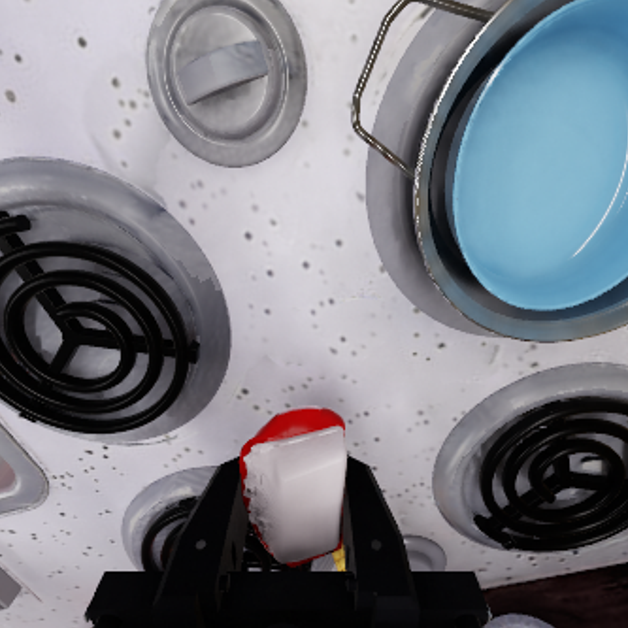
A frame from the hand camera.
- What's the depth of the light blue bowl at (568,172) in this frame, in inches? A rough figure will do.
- 6 inches
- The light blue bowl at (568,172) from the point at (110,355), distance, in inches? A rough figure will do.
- 8 inches
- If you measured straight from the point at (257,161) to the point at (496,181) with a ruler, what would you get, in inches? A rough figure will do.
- 3 inches
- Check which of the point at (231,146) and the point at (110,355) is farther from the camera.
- the point at (110,355)
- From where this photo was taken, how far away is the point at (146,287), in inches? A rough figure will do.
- 6 inches
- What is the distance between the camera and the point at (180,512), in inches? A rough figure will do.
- 8 inches
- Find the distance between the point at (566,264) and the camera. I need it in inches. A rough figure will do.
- 6 inches
